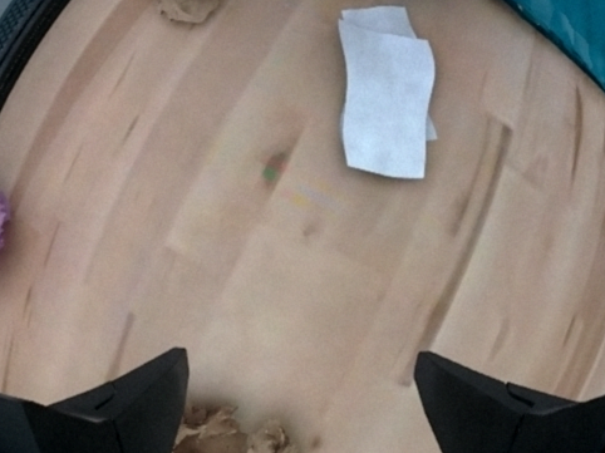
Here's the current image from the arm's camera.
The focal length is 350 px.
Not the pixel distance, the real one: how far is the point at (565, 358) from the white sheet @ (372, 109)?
That's roughly 24.2 cm.
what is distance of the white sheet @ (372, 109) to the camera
It's about 20.4 cm away.
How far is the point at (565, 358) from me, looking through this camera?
Maybe 21.1 cm.
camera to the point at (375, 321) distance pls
Maybe 20.2 cm.
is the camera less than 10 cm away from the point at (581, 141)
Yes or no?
No
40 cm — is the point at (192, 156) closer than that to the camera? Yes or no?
Yes
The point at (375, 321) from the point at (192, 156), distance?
About 14.9 cm, straight-line.
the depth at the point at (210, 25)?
The camera is 20.9 cm from the point at (210, 25).
